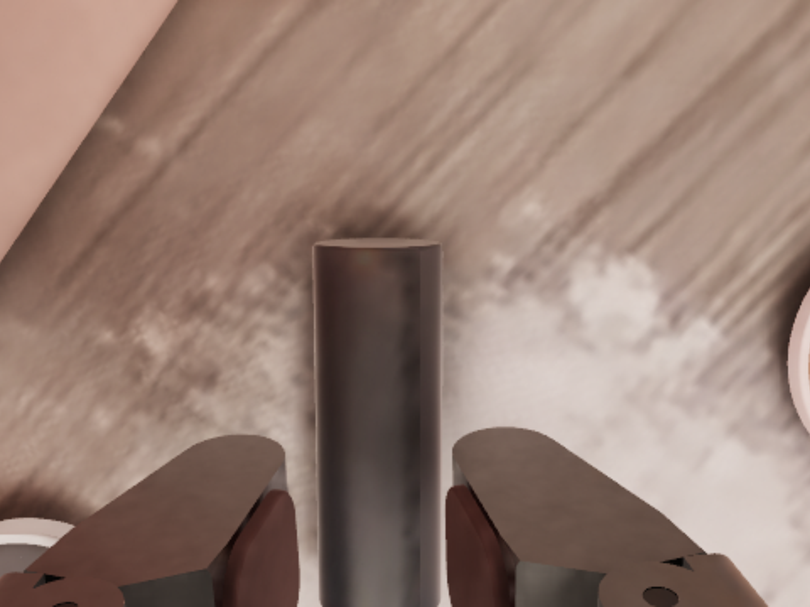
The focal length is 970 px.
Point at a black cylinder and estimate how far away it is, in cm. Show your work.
Position in the image: (385, 307)
Opposite edges: (315, 422), (441, 422)
Apparent span = 441 − 315 = 126 px
Physical span ≈ 2.9 cm
Distance = focal length × physical span / apparent span = 970 × 2.9 / 126 = 22.3 cm
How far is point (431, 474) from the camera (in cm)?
22.4
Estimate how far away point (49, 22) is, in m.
0.159
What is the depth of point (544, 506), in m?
0.165
